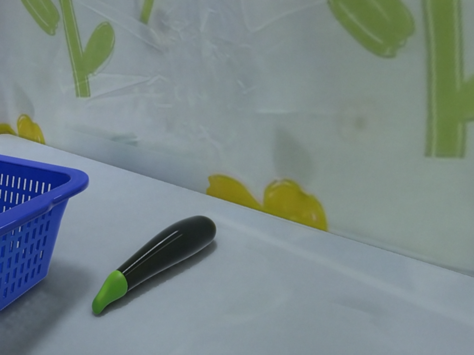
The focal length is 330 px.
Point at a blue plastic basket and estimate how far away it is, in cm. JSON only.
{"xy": [35, 230], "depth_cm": 28.8}
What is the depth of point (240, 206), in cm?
53.5
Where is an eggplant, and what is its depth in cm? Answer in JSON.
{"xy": [177, 250], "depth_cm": 35.9}
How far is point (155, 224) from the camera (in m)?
0.460
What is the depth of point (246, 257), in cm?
40.3
